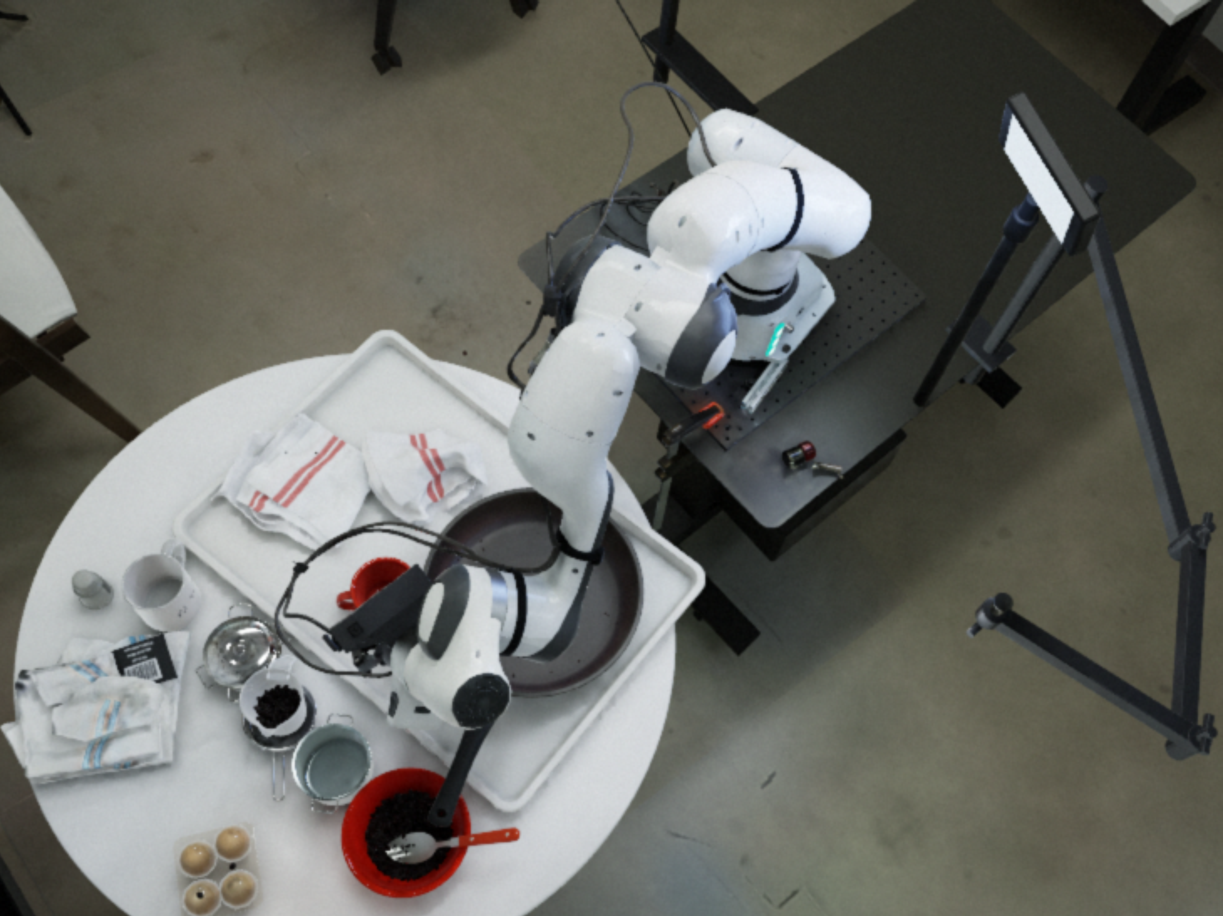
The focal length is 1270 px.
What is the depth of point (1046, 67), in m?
2.262
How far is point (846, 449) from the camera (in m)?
1.904
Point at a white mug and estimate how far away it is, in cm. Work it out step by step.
Location: (154, 578)
Opposite edges: (144, 556), (189, 623)
Size in the image = sqrt((189 - 144)**2 + (623 - 556)**2) = 81 px
Actual size ~ 11.5 cm
Depth = focal length * actual size / size in the image = 1270 * 11.5 / 81 = 180.3 cm
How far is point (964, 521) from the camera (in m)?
2.784
